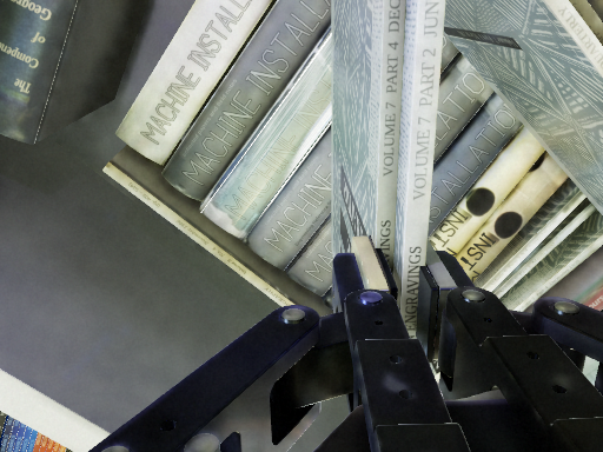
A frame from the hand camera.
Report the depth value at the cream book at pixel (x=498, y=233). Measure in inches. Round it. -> 17 inches
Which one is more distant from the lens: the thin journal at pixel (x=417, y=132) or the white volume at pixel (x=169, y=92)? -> the white volume
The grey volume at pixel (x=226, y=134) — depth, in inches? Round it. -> 15 inches
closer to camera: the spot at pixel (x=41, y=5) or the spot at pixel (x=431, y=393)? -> the spot at pixel (x=431, y=393)
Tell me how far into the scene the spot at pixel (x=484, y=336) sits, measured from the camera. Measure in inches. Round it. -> 4 inches
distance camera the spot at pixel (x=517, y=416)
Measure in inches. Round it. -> 3 inches
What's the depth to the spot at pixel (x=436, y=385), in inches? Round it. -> 3 inches
